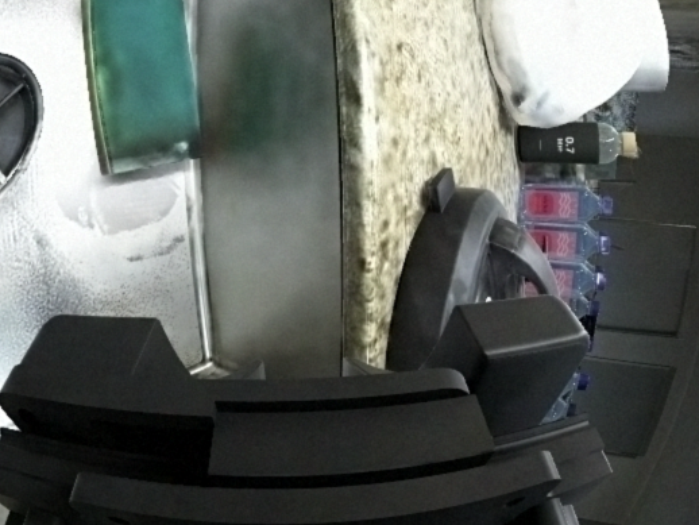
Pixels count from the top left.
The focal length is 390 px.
What's the distance from my viewpoint to the black bottle seen at 597,151 in cm? Tell me briefly. Looks like 56.1 cm.
depth of the water bottle seen at 537,197
Report lengths in cm. Tell me briefly. 63.1 cm.
i need the depth for the white plastic bag seen at 579,30
Report lengths in cm. Tell me briefly. Roughly 33.5 cm.
Between the black bottle seen at 597,151 and the water bottle seen at 537,197, what's the distance in cm? Tell me briefly. approx 13.6 cm
